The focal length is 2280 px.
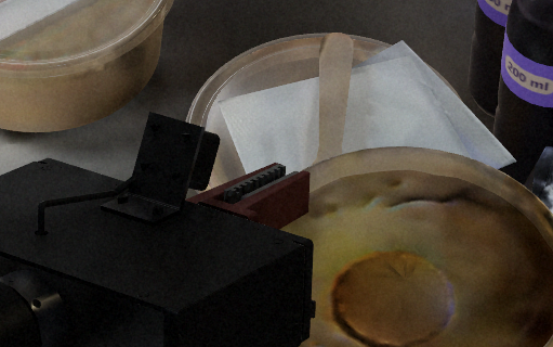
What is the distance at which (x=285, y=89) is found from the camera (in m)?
1.13

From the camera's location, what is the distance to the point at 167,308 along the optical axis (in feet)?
2.73

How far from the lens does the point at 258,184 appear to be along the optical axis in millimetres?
984

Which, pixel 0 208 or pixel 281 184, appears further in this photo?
pixel 281 184

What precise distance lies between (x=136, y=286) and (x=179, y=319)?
0.03 metres

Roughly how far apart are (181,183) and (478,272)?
5.75 inches

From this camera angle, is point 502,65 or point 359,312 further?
point 502,65

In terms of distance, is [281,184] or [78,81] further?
[78,81]

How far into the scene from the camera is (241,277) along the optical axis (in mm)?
858

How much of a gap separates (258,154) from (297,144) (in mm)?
20

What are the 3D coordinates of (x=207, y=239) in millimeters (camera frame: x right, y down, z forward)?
(-27, 26, 891)

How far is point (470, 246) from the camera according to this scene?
0.99 metres

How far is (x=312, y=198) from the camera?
39.77 inches

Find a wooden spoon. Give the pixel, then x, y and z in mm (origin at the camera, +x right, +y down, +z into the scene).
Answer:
(332, 128), at (27, -22, 1112)

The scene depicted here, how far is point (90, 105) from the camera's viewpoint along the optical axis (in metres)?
1.19

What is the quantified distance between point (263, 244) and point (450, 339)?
0.11 meters

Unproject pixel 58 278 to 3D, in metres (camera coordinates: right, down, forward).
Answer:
(-0.082, 0.039, 0.858)

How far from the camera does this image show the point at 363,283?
3.195ft
